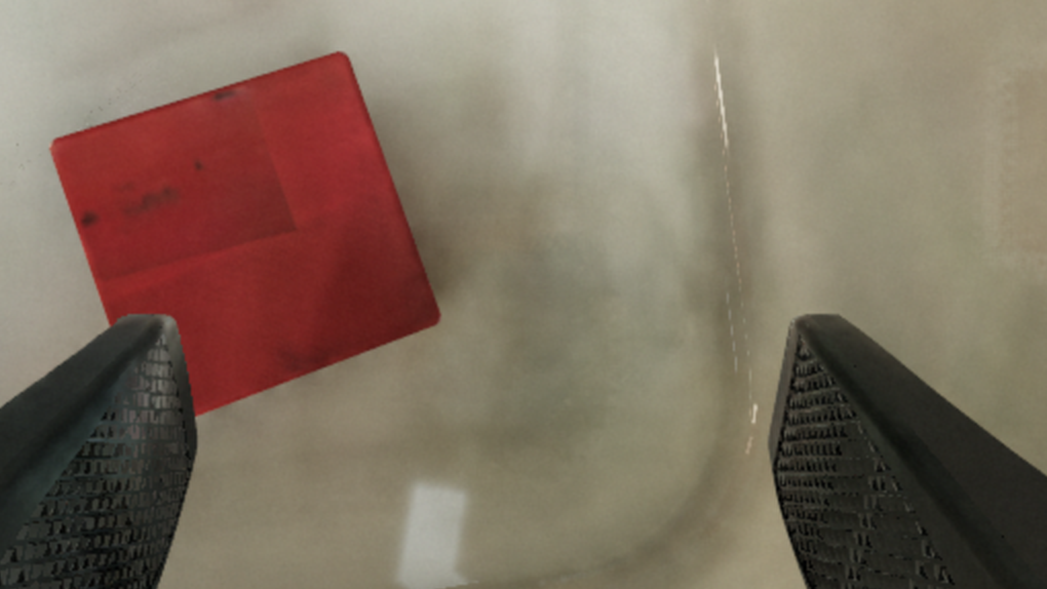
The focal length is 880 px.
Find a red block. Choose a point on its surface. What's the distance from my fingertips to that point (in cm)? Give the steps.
Where the fingertips would meet: at (480, 378), depth ≈ 10.7 cm
Red block: at (317, 284), depth ≈ 14.5 cm
Forward = object depth - fingertip depth = 14.5 - 10.7 = 3.8 cm
Right of the fingertips ≈ -2.7 cm
Down from the fingertips ≈ -0.7 cm
Straight-line distance = sqrt(forward^2 + right^2 + down^2) = sqrt(3.8^2 + (-2.7)^2 + (-0.7)^2) = 4.7 cm
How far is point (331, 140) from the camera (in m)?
0.15
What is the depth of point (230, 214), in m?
0.14
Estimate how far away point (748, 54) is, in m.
0.20
